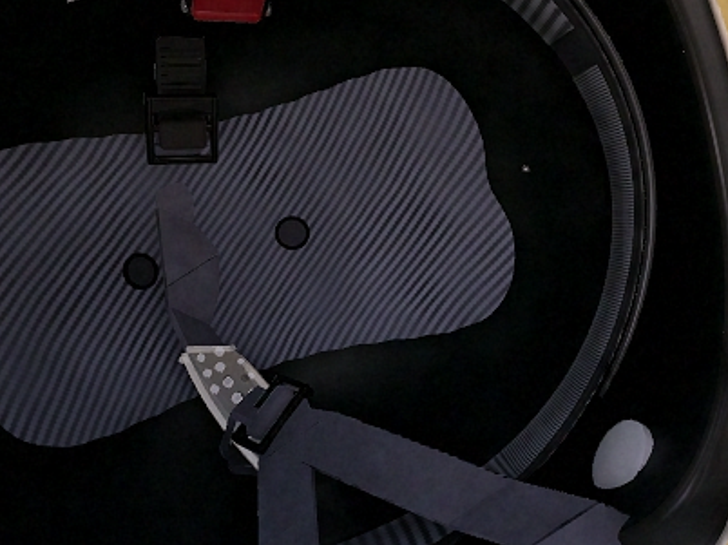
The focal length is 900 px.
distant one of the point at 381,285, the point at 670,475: the point at 381,285
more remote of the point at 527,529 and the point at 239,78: the point at 239,78
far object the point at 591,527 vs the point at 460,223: the point at 460,223
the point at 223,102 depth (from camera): 0.287 metres
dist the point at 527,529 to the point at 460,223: 0.115 metres
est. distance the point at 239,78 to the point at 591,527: 0.173 metres
